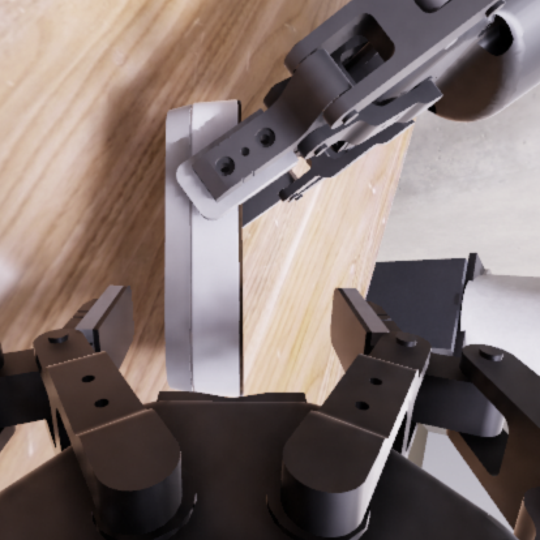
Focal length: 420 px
### Estimate how much forward motion is left before the fingertips draw level with pixel (368, 273). In centimetres, please. Number only.
21.6

### which way to nudge the arm for pixel (368, 273), left or right
right

### lateral offset of pixel (290, 205) from the gripper fingers in centimetres? Number only. Positive means left.
-4.1

### What forward advance puts the fingertips level with pixel (290, 205) in centimetres? Number only.
15.6

### How much higher or lower than the tool line is pixel (290, 205), as seen by the wrist camera in centimetres? Number only. Positive means up.
+1.1

